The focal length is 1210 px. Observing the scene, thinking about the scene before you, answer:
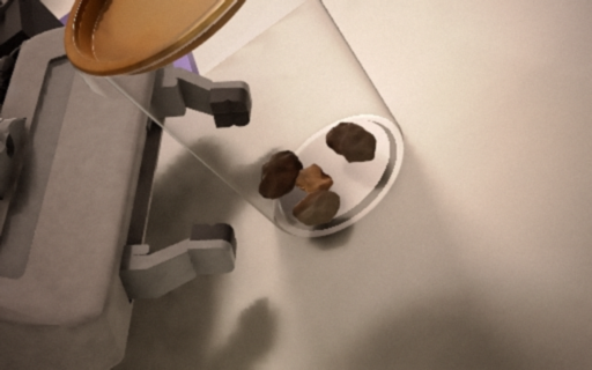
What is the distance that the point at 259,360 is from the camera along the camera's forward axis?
517 millimetres

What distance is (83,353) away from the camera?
0.504 m

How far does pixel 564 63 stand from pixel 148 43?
0.596 feet

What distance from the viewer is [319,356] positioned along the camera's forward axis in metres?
0.499

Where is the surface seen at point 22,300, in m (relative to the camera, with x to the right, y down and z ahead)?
(-0.113, 0.048, 0.504)

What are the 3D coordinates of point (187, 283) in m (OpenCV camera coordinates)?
(-0.051, 0.047, 0.575)

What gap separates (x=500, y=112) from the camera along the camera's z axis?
52.9 cm

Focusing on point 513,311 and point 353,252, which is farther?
point 353,252

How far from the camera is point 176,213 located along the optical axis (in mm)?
615

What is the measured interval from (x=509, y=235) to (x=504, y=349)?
0.175 ft

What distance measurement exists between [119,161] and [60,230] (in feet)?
0.147

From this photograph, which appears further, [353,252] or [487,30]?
[487,30]

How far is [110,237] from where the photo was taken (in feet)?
1.720

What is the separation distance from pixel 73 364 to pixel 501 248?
0.185m

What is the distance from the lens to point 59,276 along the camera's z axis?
0.513 metres

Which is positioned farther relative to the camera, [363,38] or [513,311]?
[363,38]

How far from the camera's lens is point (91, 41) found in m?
0.499

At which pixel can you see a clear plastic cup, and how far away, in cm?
[235,81], 46.6 cm
